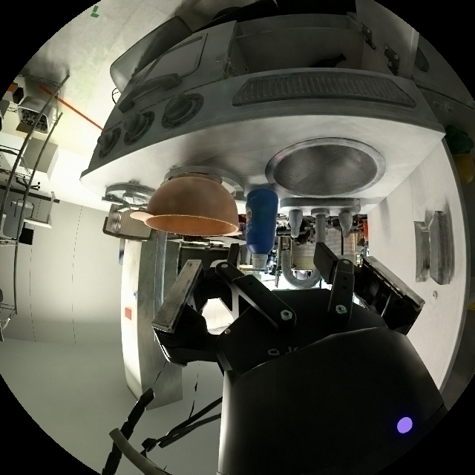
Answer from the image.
range to the tap spout at x=300, y=283 from gripper tips - 19.8 centimetres
required lateral move for the oven knob at x=102, y=139 - left
TCP lateral offset to the sink basin at x=333, y=164 - right by 11.5 centimetres
left or right from the jaws to the pink orange bowl at x=198, y=208 - left
